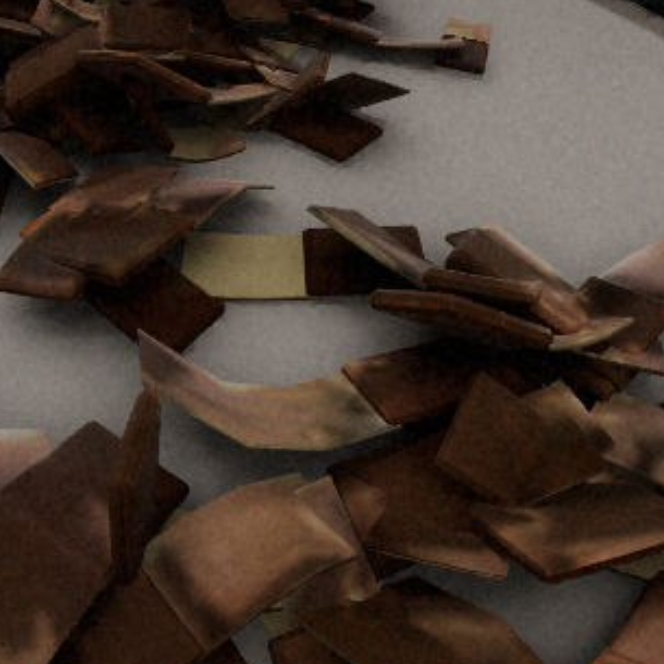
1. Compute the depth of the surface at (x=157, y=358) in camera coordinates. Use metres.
Around 0.09 m.
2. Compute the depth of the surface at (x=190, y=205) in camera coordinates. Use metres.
Around 0.11 m.
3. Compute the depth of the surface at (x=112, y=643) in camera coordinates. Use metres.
Around 0.07 m.
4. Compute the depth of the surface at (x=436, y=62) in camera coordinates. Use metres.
Around 0.18 m.
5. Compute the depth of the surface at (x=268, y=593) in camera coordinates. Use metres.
Around 0.07 m.
